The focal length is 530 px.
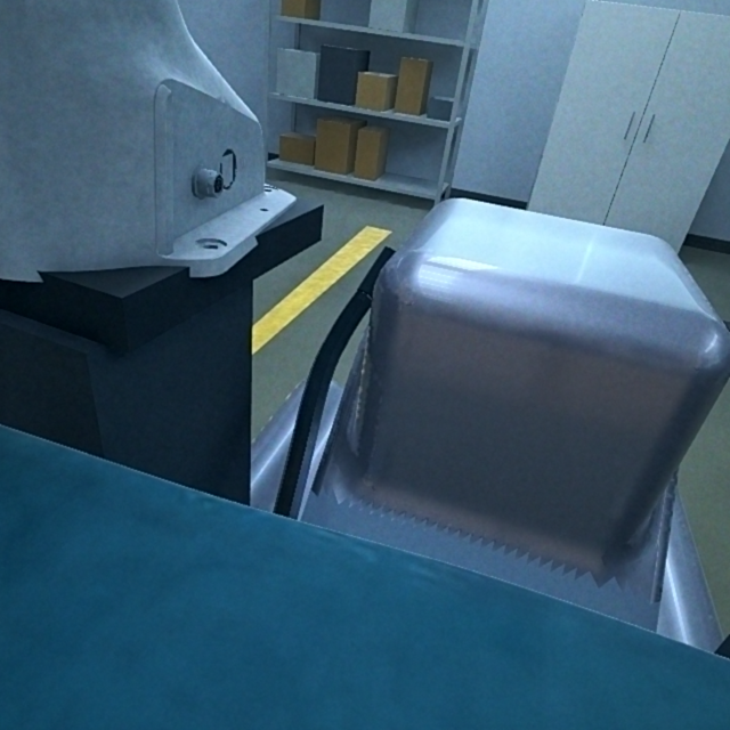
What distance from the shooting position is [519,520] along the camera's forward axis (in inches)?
14.03

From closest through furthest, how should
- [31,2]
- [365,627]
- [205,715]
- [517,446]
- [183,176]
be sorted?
[205,715] → [365,627] → [31,2] → [183,176] → [517,446]

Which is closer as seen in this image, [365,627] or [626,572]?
[365,627]

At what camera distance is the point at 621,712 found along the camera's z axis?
13.0 centimetres

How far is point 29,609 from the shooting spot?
0.438 feet

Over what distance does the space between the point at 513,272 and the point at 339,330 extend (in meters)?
0.122

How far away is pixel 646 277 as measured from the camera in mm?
325

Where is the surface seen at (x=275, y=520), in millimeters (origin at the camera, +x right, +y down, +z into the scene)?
(-28, 49, 167)

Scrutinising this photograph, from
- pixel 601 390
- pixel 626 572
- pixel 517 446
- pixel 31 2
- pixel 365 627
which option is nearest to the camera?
pixel 365 627

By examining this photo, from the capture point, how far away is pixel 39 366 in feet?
0.836

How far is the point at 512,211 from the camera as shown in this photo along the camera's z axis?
42.7 cm

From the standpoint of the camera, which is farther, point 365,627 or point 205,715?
point 365,627

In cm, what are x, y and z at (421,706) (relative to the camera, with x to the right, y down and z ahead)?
(1.3, 8.1, 12.5)

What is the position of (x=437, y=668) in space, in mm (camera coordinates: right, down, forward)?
(18, 77, 133)

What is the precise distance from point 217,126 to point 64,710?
27.1cm

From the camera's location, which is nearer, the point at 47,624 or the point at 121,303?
the point at 47,624

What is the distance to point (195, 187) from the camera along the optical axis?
27.8 cm

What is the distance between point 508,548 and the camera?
363mm

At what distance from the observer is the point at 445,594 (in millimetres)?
152

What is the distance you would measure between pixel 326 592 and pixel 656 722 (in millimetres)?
87

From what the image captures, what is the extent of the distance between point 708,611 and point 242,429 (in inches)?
20.88

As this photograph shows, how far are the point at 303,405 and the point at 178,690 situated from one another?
0.715ft

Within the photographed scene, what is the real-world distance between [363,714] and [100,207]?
0.743ft
